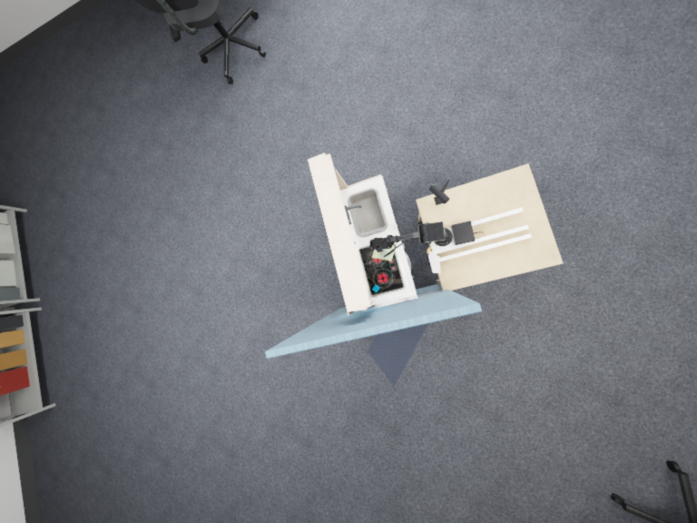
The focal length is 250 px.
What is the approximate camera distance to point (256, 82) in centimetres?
221.5

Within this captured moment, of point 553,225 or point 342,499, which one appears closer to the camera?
point 553,225

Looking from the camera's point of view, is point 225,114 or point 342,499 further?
point 225,114

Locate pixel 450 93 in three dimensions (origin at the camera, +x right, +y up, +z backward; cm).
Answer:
(74.4, 122.7, -185.4)

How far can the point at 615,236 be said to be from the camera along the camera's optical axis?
5.263 feet

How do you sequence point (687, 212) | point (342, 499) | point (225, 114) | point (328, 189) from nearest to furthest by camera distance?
point (328, 189), point (687, 212), point (342, 499), point (225, 114)

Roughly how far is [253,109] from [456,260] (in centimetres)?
210.8

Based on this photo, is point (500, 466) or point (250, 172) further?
point (250, 172)

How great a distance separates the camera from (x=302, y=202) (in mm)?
2080

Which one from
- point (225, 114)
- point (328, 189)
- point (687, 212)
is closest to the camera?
point (328, 189)

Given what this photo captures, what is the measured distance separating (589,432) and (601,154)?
1.765 metres

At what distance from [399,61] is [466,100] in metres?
0.602

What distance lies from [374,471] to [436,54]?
10.231 feet

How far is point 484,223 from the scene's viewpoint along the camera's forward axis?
130.7cm

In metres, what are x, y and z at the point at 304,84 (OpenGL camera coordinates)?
(-0.366, 1.466, -2.113)

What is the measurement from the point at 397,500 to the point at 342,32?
360.8 cm

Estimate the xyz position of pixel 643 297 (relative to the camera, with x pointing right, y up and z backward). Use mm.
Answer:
(1814, -220, -1562)

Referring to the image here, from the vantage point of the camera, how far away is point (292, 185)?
2.105m

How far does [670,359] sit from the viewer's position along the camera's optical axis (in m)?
1.524

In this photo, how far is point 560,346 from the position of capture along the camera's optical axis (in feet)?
5.411

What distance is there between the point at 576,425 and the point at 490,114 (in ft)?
6.979

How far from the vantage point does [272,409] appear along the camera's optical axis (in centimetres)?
207.5

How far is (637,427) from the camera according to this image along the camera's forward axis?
1.547 metres
